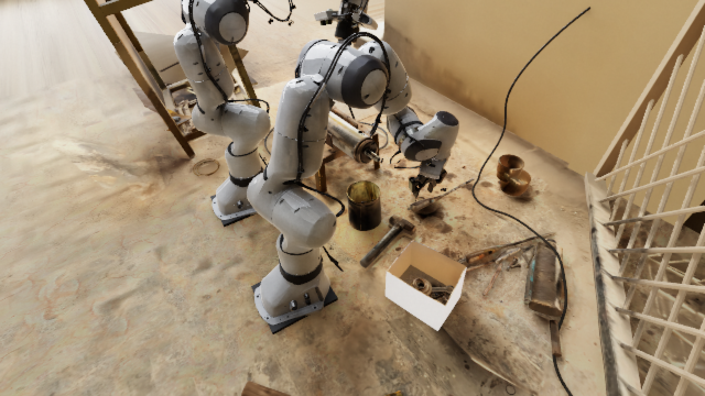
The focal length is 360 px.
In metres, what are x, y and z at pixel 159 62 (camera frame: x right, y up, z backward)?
(-1.047, 0.737, -1.970)

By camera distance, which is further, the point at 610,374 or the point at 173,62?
the point at 173,62

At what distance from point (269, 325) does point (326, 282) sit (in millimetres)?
195

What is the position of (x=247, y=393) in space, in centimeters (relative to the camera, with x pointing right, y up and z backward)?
(-24.9, -46.2, -86.0)

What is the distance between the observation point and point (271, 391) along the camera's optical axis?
33.96 inches

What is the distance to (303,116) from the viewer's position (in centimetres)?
68.2

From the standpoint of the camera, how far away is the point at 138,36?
6.570ft

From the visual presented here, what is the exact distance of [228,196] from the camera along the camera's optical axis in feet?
4.159

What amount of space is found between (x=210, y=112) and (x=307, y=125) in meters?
0.497

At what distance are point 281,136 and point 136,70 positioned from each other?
88.3cm

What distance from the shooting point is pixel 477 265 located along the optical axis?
1.116 m

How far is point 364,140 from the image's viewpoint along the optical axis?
119.7cm

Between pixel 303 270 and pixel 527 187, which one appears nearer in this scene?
pixel 303 270

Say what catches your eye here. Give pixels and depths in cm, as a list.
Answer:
- thick dark brown block [542,276]: 104.9 cm
- open cardboard box [407,270]: 110.5 cm
- club hammer [398,229]: 120.5 cm
- silver metal cylinder [358,142]: 119.4 cm
- dark metal can [355,191]: 125.5 cm
- brown frame stand [104,9]: 113.3 cm

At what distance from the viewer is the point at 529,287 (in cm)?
104.6

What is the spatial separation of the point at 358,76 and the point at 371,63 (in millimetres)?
37

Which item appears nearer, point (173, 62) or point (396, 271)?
point (396, 271)

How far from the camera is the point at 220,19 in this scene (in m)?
0.832
